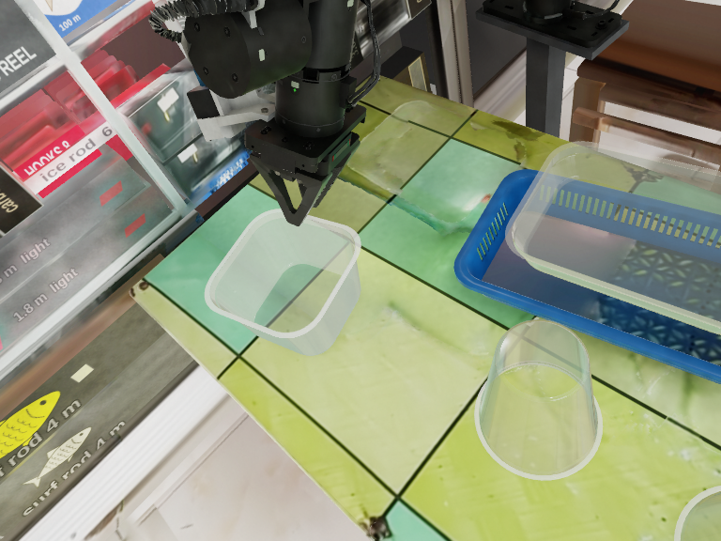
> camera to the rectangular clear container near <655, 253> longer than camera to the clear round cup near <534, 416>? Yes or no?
Yes.
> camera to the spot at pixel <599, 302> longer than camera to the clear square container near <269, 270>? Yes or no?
No.
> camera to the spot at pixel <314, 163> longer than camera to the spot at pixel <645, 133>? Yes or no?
No.
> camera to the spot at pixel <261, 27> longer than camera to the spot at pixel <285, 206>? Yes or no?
No.
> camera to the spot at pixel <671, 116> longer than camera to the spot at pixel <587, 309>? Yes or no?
Yes.
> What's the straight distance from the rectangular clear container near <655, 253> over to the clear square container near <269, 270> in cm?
39.4
